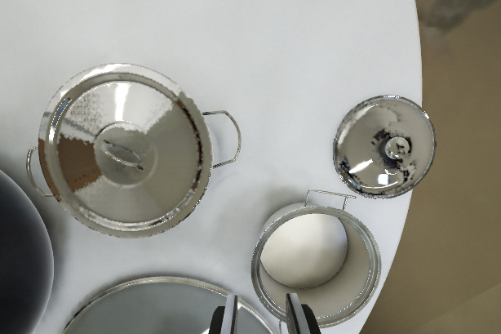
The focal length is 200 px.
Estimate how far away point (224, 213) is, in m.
0.186
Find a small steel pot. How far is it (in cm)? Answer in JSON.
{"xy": [294, 262], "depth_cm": 19.0}
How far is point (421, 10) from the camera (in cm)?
82.3
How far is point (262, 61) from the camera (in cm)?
17.0
